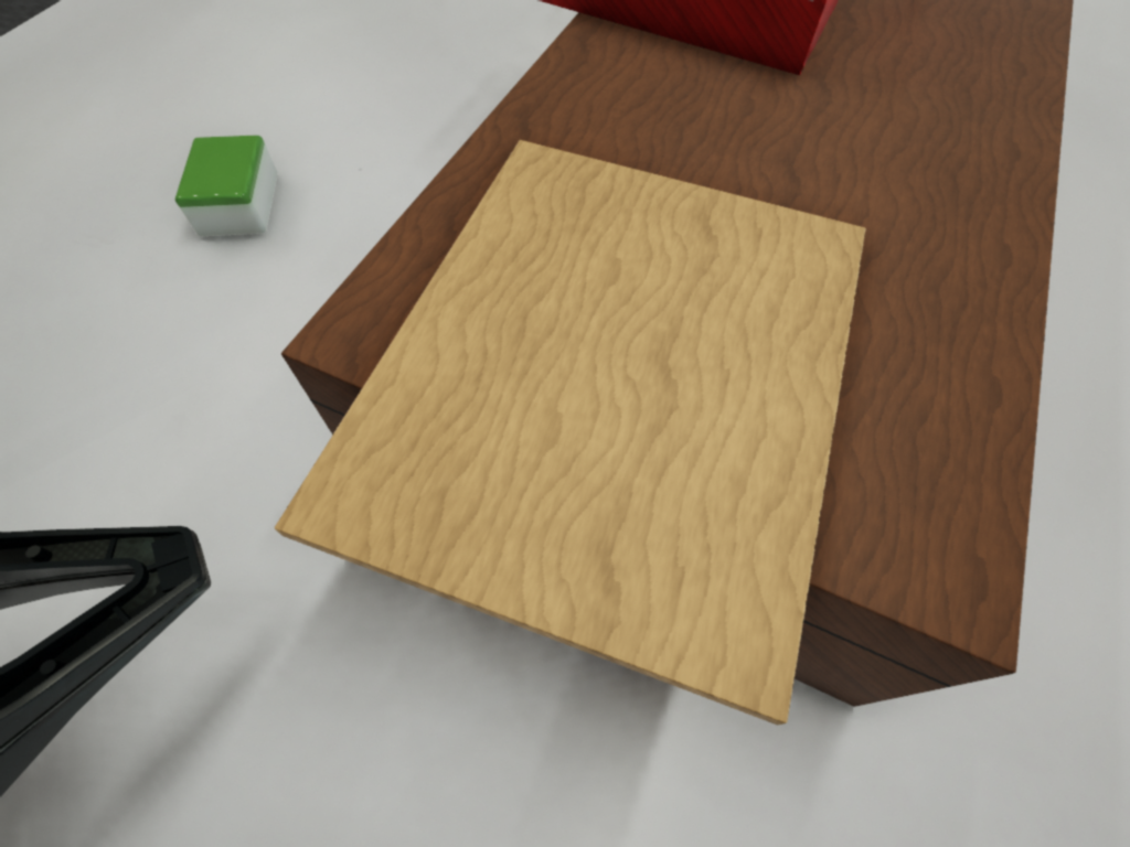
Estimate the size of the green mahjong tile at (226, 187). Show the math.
Actual size ≈ 5.6 cm
Endpoints: (226, 136), (226, 234)
Size in pixels = 234 − 136 = 98 px
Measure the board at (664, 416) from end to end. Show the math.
Actual size ≈ 13.2 cm
Endpoints: (407, 318), (826, 478)
Size in pixels = √((826 − 407)² + (478 − 318)²) = 449 px
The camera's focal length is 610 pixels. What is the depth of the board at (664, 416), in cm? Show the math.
Distance = focal length × actual size / size in pixels = 610 × 13.2 / 449 = 17.9 cm
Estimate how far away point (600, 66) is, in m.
0.270
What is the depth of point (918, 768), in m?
0.217
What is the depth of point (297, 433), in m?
0.277
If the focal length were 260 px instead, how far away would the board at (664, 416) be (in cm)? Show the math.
Distance = focal length × actual size / size in pixels = 260 × 13.2 / 449 = 7.6 cm
